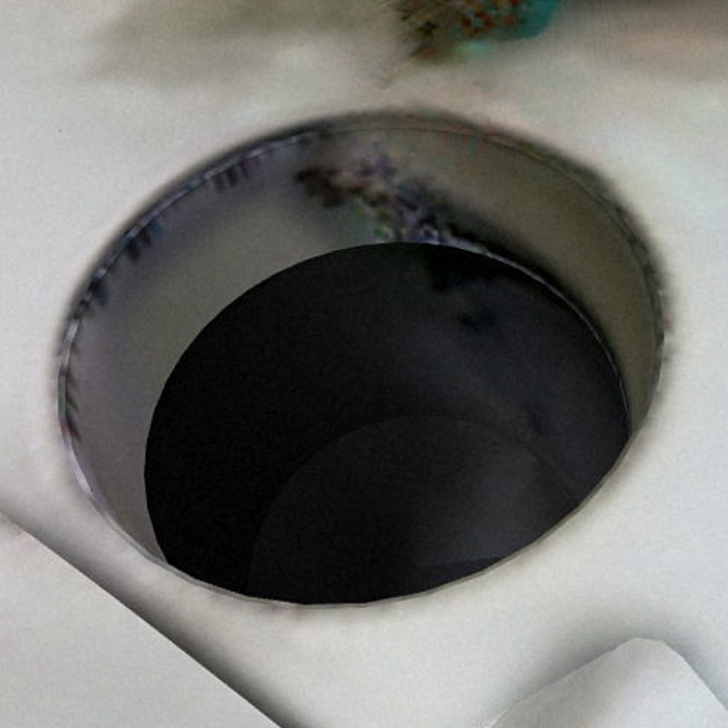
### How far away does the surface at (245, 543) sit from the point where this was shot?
4.6 inches

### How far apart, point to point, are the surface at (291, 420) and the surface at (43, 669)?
3.1 inches

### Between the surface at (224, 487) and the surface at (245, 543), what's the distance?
0.5 inches

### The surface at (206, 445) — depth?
3.9 inches

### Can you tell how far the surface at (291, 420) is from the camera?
4.6 inches

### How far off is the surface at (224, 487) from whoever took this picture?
4.2 inches

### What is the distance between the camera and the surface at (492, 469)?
4.8 inches

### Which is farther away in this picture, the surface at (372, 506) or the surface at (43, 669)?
the surface at (372, 506)

